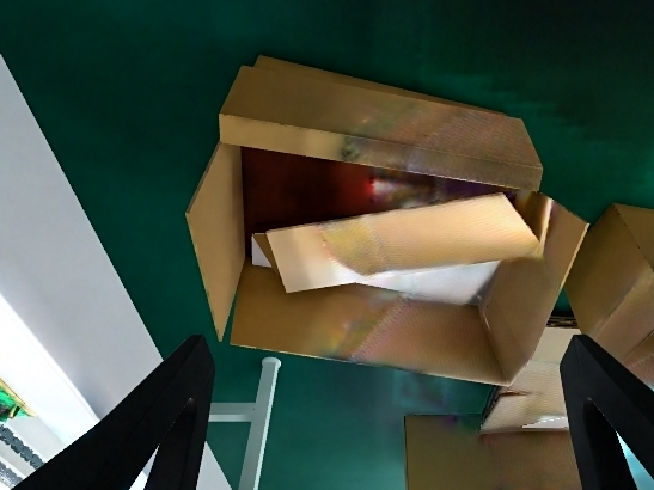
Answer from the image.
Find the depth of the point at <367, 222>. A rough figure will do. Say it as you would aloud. Sixty-three centimetres.
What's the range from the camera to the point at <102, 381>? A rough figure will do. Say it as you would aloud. Thirty-nine centimetres.
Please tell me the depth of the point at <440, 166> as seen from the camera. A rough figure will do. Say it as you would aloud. Sixty-eight centimetres.
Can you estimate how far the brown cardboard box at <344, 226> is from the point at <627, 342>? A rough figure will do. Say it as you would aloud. Sixty-three centimetres.
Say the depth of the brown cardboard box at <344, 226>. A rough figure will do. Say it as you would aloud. Sixty-four centimetres.
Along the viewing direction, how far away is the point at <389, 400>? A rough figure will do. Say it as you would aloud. One hundred fifty-nine centimetres.
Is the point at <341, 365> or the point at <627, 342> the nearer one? The point at <627, 342>.
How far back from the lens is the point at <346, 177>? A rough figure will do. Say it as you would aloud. Eighty centimetres.
